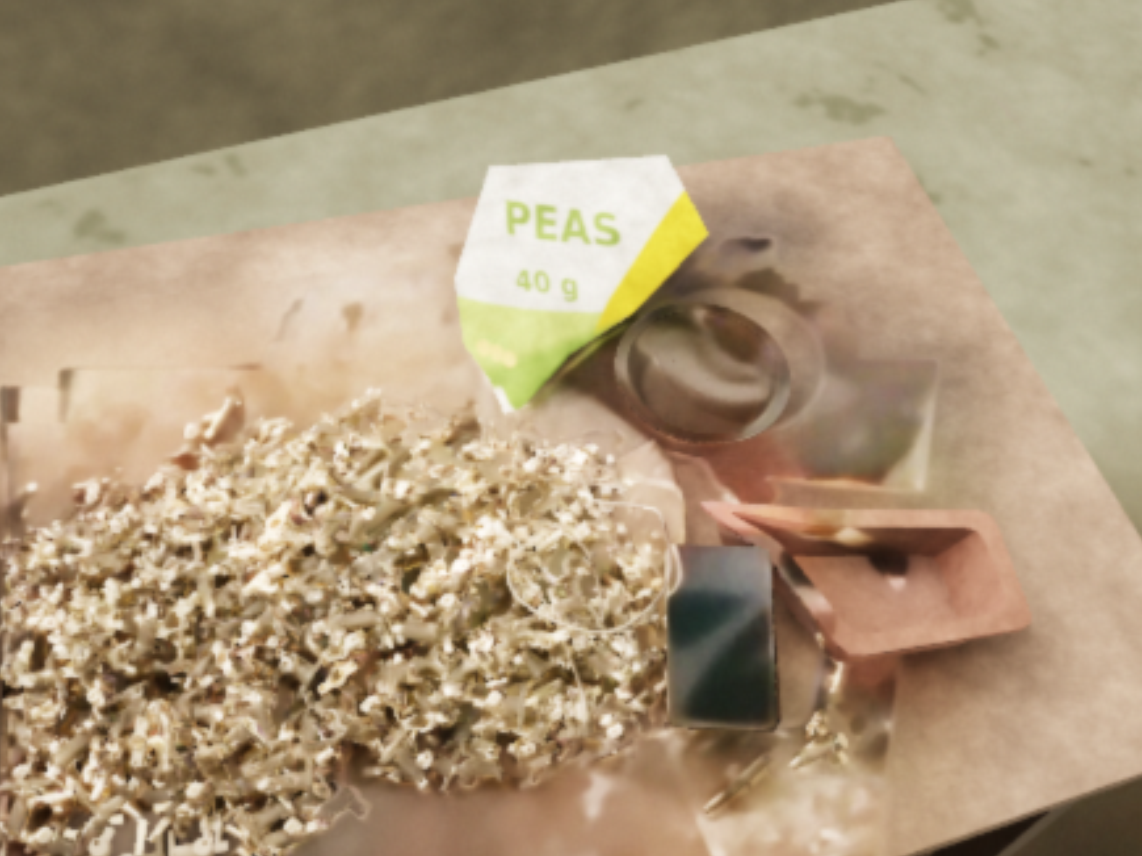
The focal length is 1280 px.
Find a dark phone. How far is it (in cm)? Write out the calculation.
Position in the image: (712, 592)
Opposite edges: (721, 546), (721, 729)
Apparent size = 729 − 546 = 183 px
Physical size ≈ 14.9 cm
Distance from the camera = focal length × physical size / apparent size = 1280 × 14.9 / 183 = 104.2 cm
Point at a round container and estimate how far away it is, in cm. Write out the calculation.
Position in the image: (683, 392)
Opposite edges: (614, 374), (789, 374)
Apparent size = 789 − 614 = 175 px
Physical size ≈ 16.8 cm
Distance from the camera = focal length × physical size / apparent size = 1280 × 16.8 / 175 = 122.9 cm
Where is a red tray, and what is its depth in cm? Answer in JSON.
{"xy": [878, 586], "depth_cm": 113.7}
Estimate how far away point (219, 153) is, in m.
2.537
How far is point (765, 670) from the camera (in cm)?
103.5
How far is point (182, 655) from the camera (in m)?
0.988
